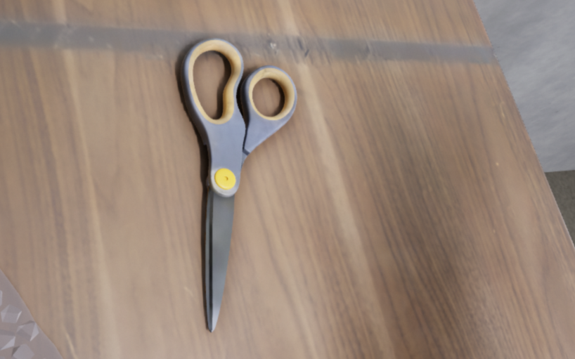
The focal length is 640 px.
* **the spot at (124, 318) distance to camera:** 348 millimetres
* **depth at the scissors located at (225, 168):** 403 millimetres
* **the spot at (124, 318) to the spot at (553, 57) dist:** 1071 millimetres
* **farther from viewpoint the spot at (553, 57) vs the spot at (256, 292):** The spot at (553, 57)
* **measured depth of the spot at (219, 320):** 372 millimetres
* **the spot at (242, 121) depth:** 423 millimetres
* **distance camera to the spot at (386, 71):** 526 millimetres
